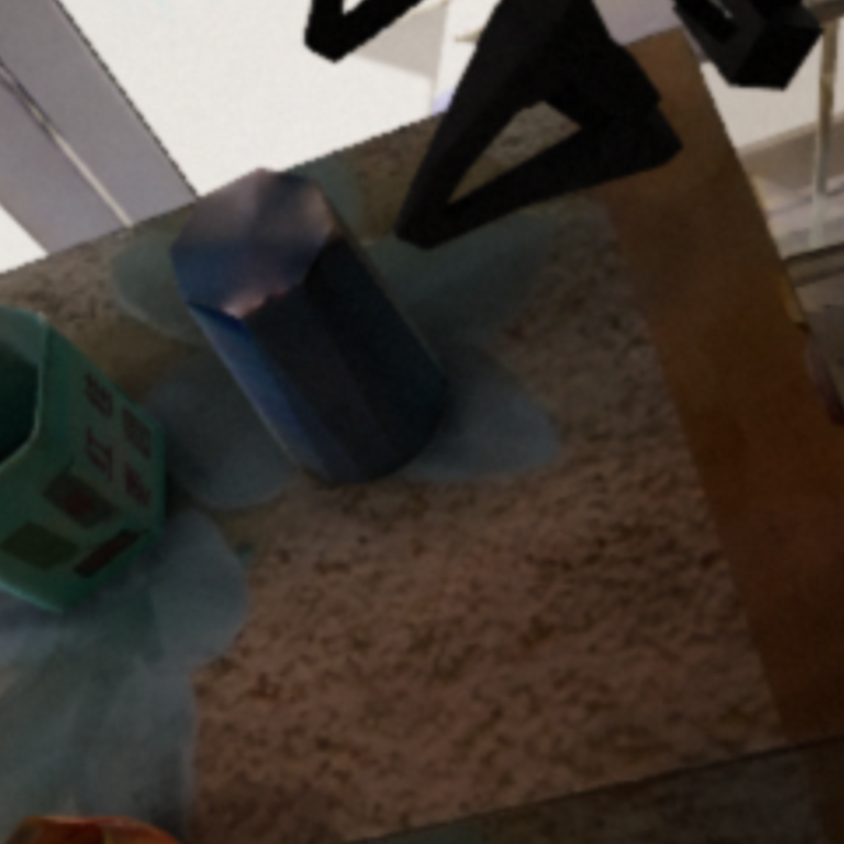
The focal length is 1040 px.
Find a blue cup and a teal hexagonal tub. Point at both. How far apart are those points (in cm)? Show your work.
Blue cup: pixel (288, 278), depth ~ 33.9 cm
Teal hexagonal tub: pixel (82, 495), depth ~ 40.9 cm
Offset in the image plane ~ 11.3 cm
Depth offset = 40.9 - 33.9 = 7.0 cm
Straight-line distance = sqrt(offset in the image plane**2 + depth offset**2) = sqrt(11.3**2 + 7.0**2) = 13.3 cm
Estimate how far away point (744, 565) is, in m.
0.374
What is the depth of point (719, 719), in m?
0.356
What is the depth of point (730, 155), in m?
0.448
